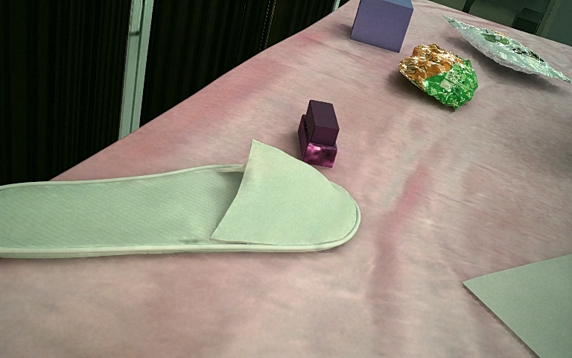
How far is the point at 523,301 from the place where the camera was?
46.3 cm

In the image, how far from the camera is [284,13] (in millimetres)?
1405

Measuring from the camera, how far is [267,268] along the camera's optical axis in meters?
0.434

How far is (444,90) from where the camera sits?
789 mm

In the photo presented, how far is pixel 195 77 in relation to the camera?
136.0 centimetres

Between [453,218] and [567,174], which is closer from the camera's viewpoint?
[453,218]

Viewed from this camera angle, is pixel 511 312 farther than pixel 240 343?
Yes

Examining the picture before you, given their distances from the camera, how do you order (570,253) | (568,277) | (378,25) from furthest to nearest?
(378,25) > (570,253) > (568,277)

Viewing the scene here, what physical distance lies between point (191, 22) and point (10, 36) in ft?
1.753

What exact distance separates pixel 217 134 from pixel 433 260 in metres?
0.234

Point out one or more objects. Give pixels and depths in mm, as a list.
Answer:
- white slipper (267,188): 471 mm
- purple block (315,139): 567 mm
- white snack bag (503,54): 937 mm
- purple cube (369,27): 922 mm

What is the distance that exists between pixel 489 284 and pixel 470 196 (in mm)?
139

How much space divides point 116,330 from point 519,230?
37.5 centimetres

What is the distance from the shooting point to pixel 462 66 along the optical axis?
860 mm

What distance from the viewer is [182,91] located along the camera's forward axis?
1.362 metres

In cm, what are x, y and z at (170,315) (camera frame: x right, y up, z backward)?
(-7.1, -8.4, -37.5)

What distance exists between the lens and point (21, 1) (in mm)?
794

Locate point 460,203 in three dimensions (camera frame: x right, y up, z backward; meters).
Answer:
(0.165, -0.024, -0.576)
